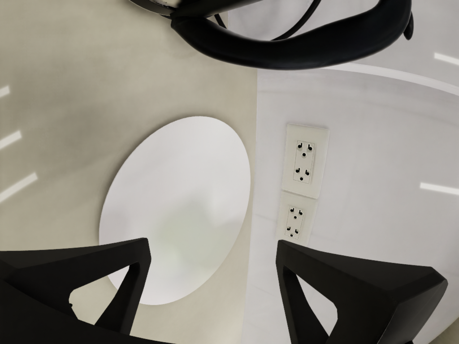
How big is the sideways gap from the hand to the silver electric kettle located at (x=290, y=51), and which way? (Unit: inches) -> 1.9 inches to the right
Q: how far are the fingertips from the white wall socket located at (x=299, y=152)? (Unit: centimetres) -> 27.0 centimetres
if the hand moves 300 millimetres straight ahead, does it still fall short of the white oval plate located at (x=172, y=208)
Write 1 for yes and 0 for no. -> 0
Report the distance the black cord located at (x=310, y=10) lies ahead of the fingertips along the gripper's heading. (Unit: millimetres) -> 87 millimetres
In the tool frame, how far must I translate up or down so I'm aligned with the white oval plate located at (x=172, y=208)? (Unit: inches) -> 1.3 inches down
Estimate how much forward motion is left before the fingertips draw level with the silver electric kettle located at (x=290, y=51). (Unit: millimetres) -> 37 millimetres
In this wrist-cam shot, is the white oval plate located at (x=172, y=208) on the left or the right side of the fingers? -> left
